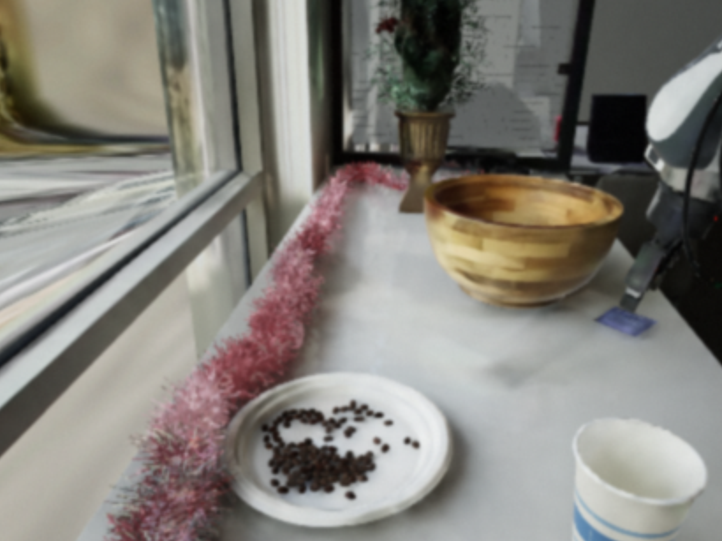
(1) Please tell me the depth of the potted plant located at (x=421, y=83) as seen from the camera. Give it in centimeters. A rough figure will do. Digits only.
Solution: 118
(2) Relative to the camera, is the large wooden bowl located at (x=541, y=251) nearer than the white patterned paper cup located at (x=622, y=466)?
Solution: No
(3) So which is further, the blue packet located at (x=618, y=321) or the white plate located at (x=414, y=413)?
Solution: blue packet
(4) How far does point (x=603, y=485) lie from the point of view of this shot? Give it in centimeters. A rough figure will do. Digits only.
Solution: 38
